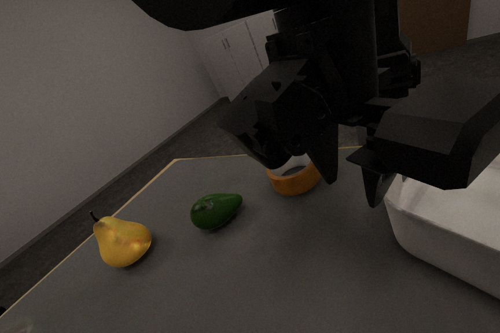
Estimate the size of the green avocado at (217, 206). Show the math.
Actual span ~ 8.8 cm
Edge pixels: (192, 223), (237, 193)
Span in the image = sqrt((237 - 192)**2 + (223 - 193)**2) = 54 px
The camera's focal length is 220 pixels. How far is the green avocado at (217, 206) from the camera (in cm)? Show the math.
Distance from the camera = focal length * actual span / span in the image = 220 * 8.8 / 54 = 35.9 cm
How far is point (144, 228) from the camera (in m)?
0.40
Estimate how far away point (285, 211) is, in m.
0.37
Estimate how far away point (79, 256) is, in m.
0.47
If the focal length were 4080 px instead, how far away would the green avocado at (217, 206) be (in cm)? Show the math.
Distance from the camera = focal length * actual span / span in the image = 4080 * 8.8 / 54 = 664.9 cm
